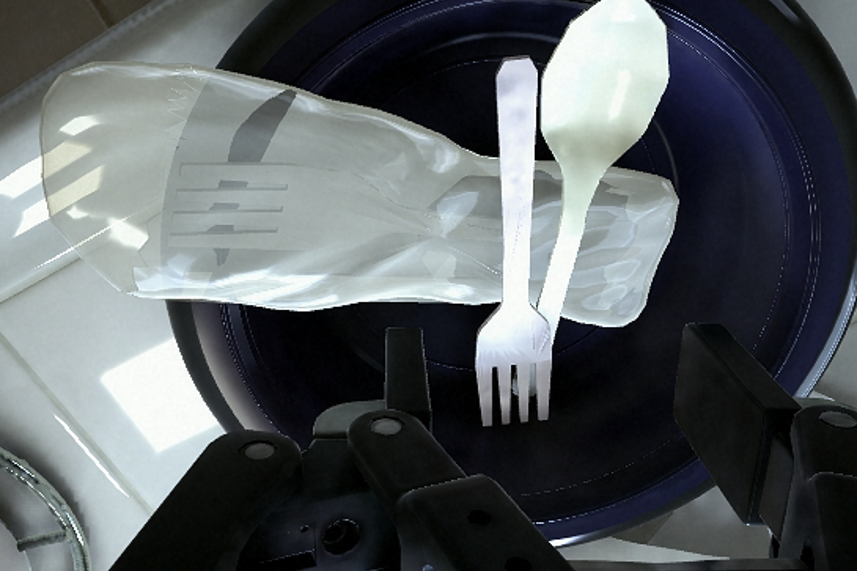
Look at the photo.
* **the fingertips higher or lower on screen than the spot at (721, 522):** Higher.
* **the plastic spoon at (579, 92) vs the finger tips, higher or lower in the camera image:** Higher.
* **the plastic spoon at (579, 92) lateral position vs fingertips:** Right 0.6 in.
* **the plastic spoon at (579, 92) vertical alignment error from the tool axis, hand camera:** Up 1.9 in.
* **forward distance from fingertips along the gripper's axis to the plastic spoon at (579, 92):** 2.5 in.
